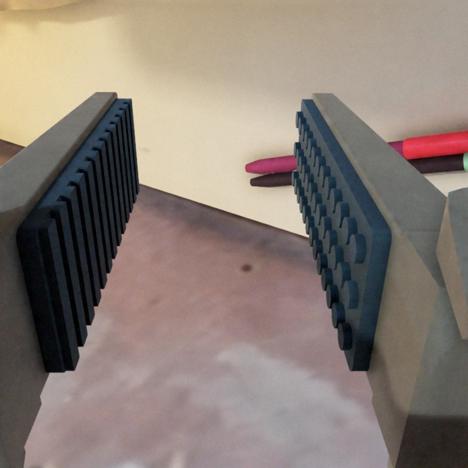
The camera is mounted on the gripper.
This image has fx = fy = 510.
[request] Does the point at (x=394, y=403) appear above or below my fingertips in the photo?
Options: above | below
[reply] below
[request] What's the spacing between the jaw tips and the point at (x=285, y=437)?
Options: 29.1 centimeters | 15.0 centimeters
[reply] 15.0 centimeters
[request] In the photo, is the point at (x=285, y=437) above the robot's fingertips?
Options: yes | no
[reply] no
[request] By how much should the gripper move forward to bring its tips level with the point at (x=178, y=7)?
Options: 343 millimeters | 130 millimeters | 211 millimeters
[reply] 211 millimeters
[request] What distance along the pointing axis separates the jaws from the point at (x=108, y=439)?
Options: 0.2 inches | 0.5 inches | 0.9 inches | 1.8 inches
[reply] 1.8 inches
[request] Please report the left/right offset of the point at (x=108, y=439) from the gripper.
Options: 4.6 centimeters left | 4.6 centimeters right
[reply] 4.6 centimeters left
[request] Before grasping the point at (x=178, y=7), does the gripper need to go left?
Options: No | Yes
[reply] Yes
